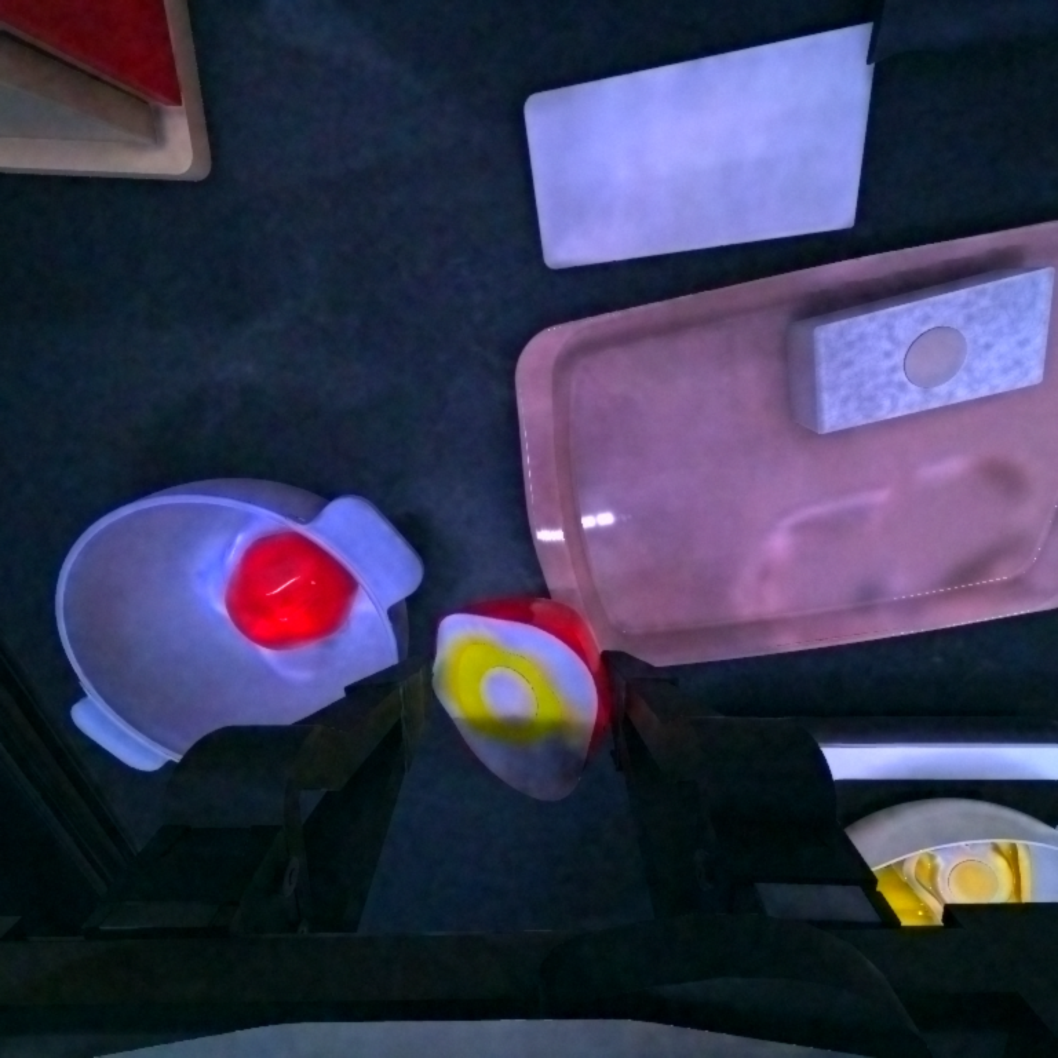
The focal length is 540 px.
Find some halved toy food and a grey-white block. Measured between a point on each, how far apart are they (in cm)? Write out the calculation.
Halved toy food: at (507, 689), depth: about 14.4 cm
Grey-white block: at (987, 343), depth: about 17.1 cm
Gap across the image: about 18.3 cm
Depth gap = 17.1 - 14.4 = 2.7 cm
Distance = sqrt(gap across the image^2 + depth gap^2) = sqrt(18.3^2 + 2.7^2) = 18.5 cm
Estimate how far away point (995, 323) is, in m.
0.169
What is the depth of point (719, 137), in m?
0.166
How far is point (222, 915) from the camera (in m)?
0.069
